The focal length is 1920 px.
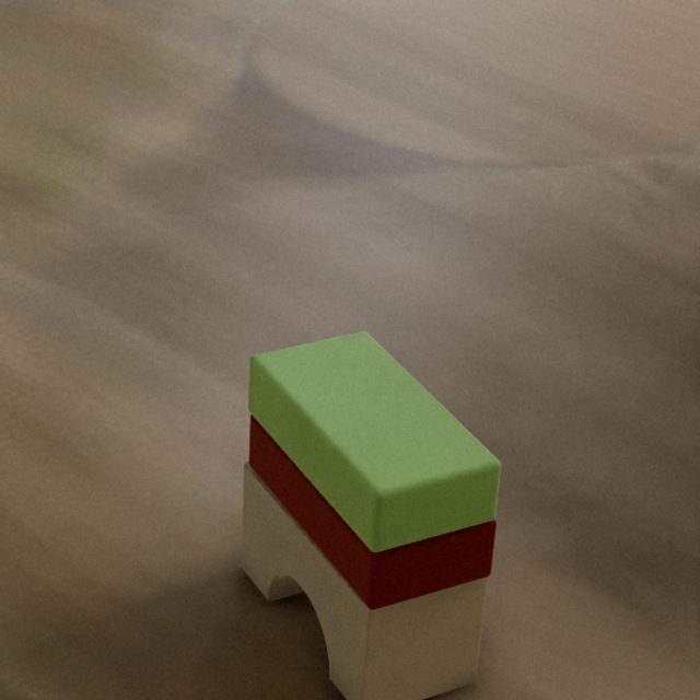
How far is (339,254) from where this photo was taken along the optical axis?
1.978 ft

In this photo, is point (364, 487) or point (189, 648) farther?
point (189, 648)

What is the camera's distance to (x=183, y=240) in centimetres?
60.6

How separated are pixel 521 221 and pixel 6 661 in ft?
0.874

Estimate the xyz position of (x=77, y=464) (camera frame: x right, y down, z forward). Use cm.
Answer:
(-7.0, 2.9, 49.5)

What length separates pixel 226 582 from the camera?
456mm

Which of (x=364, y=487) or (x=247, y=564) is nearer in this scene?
(x=364, y=487)

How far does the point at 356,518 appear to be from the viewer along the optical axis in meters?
0.394

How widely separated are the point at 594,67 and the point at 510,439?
27.4 cm

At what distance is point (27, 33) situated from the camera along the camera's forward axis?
749mm

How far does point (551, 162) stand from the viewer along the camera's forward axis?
0.671 metres

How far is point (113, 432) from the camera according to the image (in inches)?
20.03

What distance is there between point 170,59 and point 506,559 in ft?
1.076

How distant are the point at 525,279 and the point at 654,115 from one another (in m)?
0.146

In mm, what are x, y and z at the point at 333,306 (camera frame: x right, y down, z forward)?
(-5, -13, 574)

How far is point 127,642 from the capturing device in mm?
435

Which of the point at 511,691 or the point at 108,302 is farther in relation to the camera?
the point at 108,302
